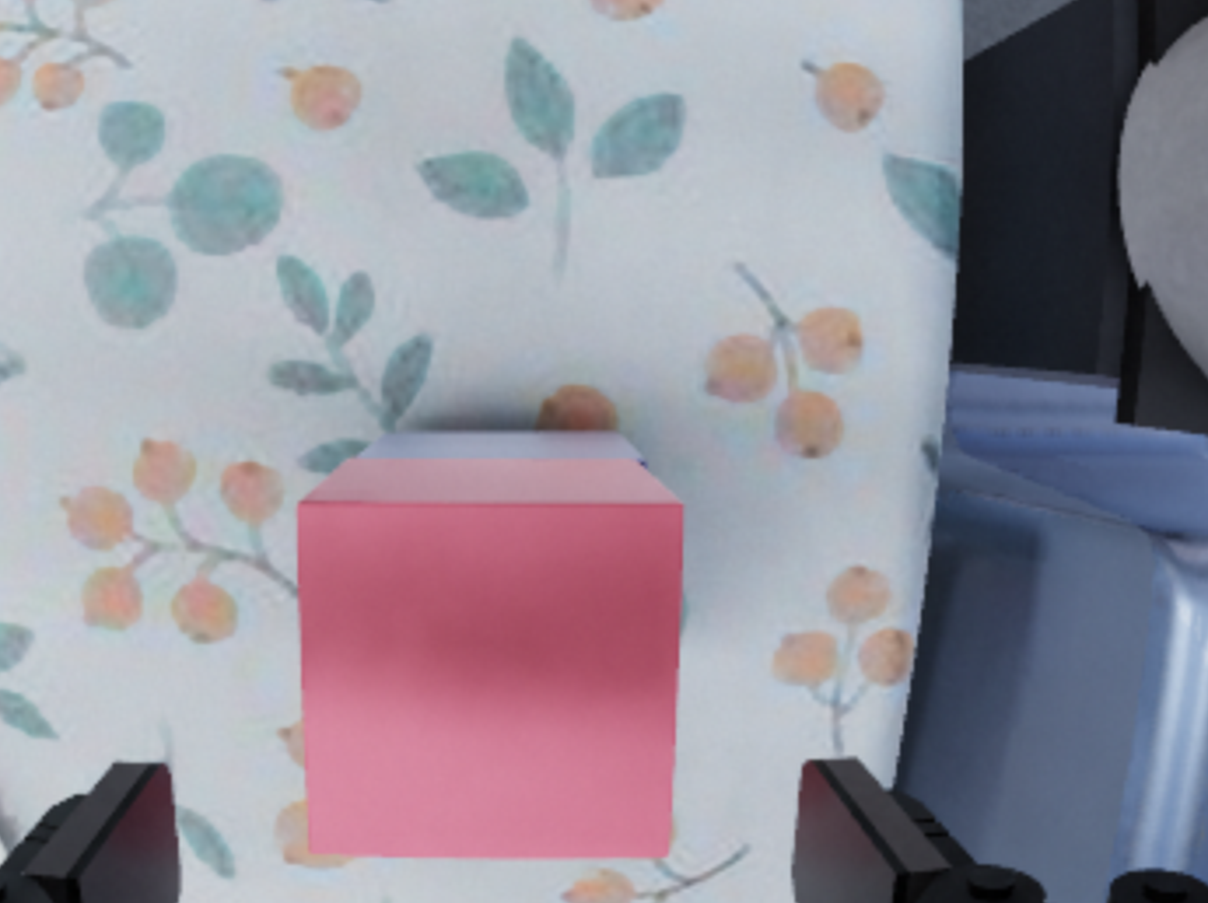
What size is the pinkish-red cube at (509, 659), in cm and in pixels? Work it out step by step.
Physical size ≈ 6.9 cm
Edge pixels: (301, 659), (678, 659)
Size in pixels = 678 − 301 = 377 px
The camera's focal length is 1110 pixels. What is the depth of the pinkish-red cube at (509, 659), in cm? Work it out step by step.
Depth = focal length × physical size / size in pixels = 1110 × 6.9 / 377 = 20.3 cm
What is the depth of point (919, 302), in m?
0.33
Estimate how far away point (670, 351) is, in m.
0.33
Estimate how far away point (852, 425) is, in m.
0.33
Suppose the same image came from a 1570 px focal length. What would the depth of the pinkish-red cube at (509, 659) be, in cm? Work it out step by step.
Depth = focal length × physical size / size in pixels = 1570 × 6.9 / 377 = 28.7 cm
